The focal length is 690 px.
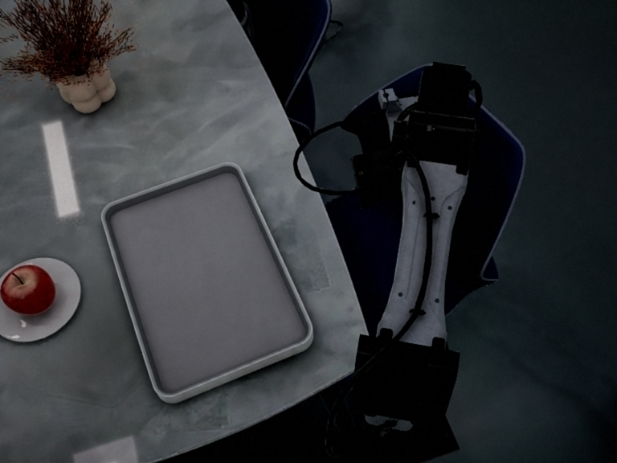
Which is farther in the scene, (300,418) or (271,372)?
(300,418)

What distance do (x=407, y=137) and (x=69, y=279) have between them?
742 mm

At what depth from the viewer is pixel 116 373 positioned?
1.104 m

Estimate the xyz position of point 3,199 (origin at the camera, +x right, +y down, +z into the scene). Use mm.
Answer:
(-574, -60, 1290)

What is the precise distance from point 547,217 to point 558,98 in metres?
0.490

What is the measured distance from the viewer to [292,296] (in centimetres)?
113.9

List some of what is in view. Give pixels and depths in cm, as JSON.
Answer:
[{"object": "red brown dried twigs", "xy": [72, 65], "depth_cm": 128.1}, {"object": "grey tray", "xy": [197, 224], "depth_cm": 122.7}, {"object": "red apple", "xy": [21, 286], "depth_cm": 110.9}]

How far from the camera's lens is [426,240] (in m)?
0.639

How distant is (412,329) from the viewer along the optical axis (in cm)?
61.9

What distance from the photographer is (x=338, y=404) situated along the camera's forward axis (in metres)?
0.601

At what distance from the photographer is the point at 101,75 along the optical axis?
134.9 centimetres

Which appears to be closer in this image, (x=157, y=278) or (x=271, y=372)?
(x=271, y=372)

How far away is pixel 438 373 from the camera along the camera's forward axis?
60.5cm

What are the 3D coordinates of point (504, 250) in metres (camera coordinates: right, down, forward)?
(0.580, 0.056, 2.024)

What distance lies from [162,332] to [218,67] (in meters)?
0.609

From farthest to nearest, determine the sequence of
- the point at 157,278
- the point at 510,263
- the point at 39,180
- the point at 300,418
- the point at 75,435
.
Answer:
the point at 510,263 > the point at 300,418 > the point at 39,180 > the point at 157,278 > the point at 75,435

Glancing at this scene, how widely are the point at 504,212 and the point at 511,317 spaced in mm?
758

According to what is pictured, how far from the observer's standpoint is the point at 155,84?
143.0cm
